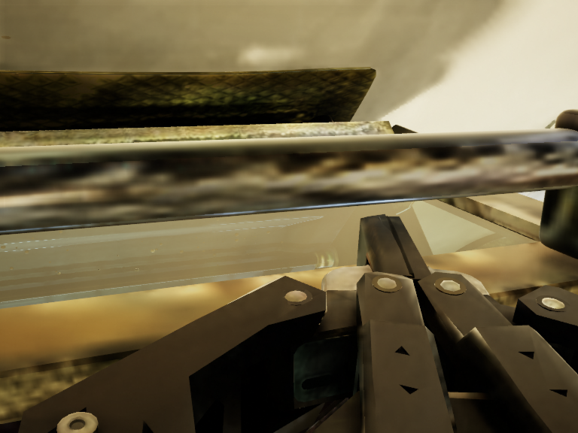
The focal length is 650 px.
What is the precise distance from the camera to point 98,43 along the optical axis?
1.050ft

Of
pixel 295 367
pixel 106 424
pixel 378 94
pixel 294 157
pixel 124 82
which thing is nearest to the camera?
pixel 106 424

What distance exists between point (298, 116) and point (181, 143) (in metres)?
0.274

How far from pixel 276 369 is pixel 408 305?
1.07 inches

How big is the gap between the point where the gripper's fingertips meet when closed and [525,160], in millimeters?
50

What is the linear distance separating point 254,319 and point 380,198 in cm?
6.5

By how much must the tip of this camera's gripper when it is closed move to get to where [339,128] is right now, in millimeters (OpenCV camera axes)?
(7, -59, 200)

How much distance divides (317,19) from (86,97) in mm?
132

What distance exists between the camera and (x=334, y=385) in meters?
0.123

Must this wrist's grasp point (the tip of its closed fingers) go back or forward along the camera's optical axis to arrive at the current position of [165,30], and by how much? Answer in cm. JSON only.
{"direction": "forward", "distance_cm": 15.2}

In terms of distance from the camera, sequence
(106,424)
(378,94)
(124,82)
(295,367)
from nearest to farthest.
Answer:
1. (106,424)
2. (295,367)
3. (124,82)
4. (378,94)

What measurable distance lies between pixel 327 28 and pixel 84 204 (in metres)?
0.252

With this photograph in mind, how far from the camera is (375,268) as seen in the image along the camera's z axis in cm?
14.2

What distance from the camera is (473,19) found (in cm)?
38.5

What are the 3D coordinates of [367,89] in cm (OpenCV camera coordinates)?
(5.0, -8.1, 41.4)

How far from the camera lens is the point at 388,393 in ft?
0.286

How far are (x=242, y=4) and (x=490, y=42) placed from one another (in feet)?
0.565

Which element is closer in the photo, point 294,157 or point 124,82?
point 294,157

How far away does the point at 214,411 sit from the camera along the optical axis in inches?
4.18

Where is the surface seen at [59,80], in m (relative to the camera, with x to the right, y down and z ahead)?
(-0.117, -0.070, 0.331)

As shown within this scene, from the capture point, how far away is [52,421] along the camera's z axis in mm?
85

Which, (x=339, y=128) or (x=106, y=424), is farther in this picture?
(x=339, y=128)

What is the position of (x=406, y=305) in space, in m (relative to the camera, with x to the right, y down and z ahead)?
(0.022, 0.016, 0.119)

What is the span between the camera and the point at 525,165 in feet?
0.587

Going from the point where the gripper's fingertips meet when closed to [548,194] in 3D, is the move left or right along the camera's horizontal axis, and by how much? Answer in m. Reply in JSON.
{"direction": "right", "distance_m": 0.060}

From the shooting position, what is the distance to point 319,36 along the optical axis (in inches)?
14.17
